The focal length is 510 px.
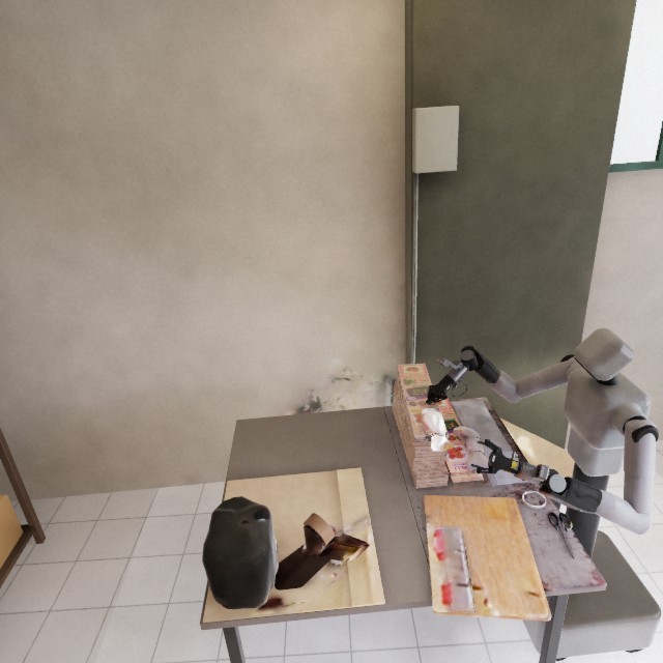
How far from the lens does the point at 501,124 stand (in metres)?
2.379

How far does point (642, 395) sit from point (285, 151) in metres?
1.889

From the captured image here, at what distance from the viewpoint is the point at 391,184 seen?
2.626 m

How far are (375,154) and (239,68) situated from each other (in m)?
0.757

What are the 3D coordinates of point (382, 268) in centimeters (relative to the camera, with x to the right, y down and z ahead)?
(28.6, -34.9, 281.5)

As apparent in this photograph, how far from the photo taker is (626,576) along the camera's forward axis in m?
2.251

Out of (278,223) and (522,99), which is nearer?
(522,99)

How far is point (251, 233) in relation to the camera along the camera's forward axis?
2684 mm

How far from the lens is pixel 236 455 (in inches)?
89.52

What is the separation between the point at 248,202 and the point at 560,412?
2227mm

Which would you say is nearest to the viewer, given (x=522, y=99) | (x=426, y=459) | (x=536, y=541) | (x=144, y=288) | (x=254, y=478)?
(x=536, y=541)

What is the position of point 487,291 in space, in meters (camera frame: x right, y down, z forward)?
(0.842, -0.215, 2.728)

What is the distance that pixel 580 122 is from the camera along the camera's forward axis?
7.865 feet

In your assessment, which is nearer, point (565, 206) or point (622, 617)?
point (622, 617)

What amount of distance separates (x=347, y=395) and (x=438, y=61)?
6.133ft

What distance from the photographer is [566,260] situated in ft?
8.801

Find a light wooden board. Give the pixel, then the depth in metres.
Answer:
(472, 548), 1.715 metres

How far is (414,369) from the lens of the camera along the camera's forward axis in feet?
7.798
